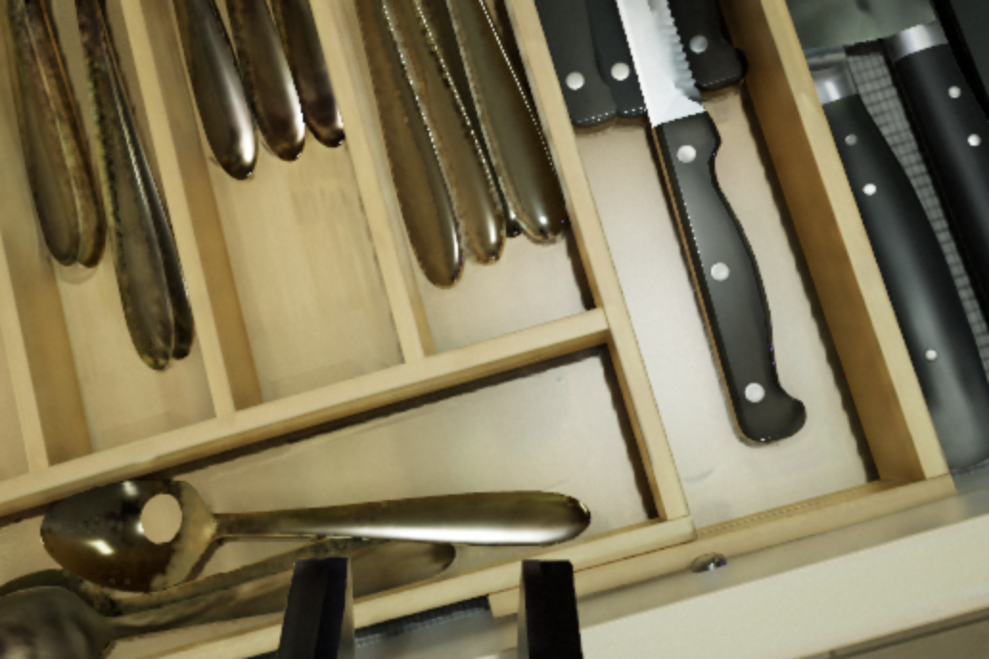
The axial distance from the jaws to the steak knife seen at [771, 420] is 155 mm.
The spot at pixel [252, 100] lies to the gripper's left.
The remaining forward travel before the fingers are even with the metal spoon seen at [16, 627] is 133 mm.
Centering the claw on the metal spoon seen at [16, 627] means moving it 138 mm left and 140 mm down.
Looking down the gripper's axis, the fingertips are behind the table knife seen at [476, 192] by 204 mm.
In the wrist view, the vertical jog that puts the tool tip in line with the spot at pixel [252, 100] is 2 mm up.
For the fingertips to be even with the spot at pixel [252, 100], the arm must advance 234 mm.
